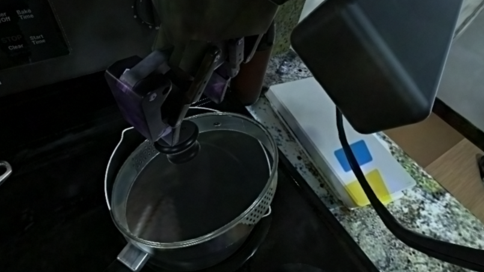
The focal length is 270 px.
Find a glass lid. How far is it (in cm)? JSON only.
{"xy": [187, 203], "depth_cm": 26.4}
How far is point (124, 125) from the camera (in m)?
0.49
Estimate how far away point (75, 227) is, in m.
0.39
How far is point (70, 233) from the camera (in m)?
0.38
